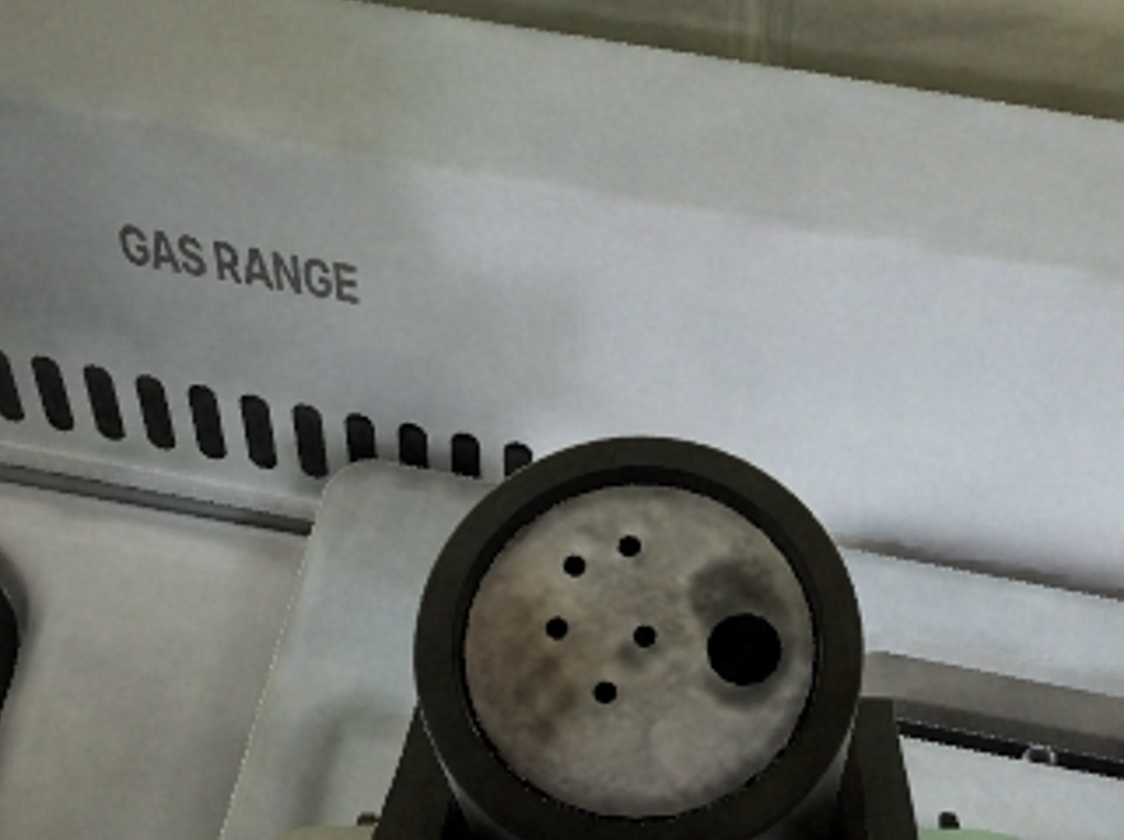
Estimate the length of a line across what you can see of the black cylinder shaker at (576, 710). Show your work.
Actual span ≈ 3.6 cm
Edge pixels: (413, 676), (843, 767)
Span in pixels = √((843 − 413)² + (767 − 676)²) = 440 px
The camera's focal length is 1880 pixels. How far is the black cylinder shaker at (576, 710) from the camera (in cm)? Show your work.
Distance from the camera = focal length × actual span / span in pixels = 1880 × 3.6 / 440 = 15.4 cm
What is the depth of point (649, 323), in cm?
34.2
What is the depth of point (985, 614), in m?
0.362
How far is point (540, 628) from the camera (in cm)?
15.7
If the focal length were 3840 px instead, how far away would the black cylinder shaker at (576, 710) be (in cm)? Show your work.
Distance from the camera = focal length × actual span / span in pixels = 3840 × 3.6 / 440 = 31.4 cm
